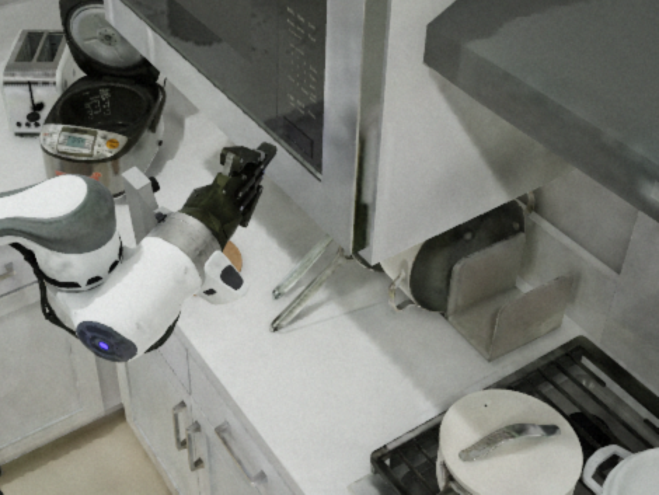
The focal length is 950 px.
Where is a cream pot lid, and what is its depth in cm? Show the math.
Pixel: (488, 441)
Opposite edges: (440, 442), (578, 442)
Apparent size = 578 − 440 = 138 px
Real size ≈ 20.2 cm
Depth = focal length × real size ÷ apparent size = 950 × 20.2 ÷ 138 = 139.1 cm
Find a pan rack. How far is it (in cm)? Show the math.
Pixel: (483, 314)
Opposite edges: (483, 248), (531, 340)
Apparent size = √((531 − 483)² + (340 − 248)²) = 104 px
Real size ≈ 19.2 cm
Depth = focal length × real size ÷ apparent size = 950 × 19.2 ÷ 104 = 175.4 cm
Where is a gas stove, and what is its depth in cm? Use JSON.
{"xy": [519, 380], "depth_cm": 165.4}
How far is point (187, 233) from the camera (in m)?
1.090
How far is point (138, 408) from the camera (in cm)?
252.8
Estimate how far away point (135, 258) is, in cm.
107.4
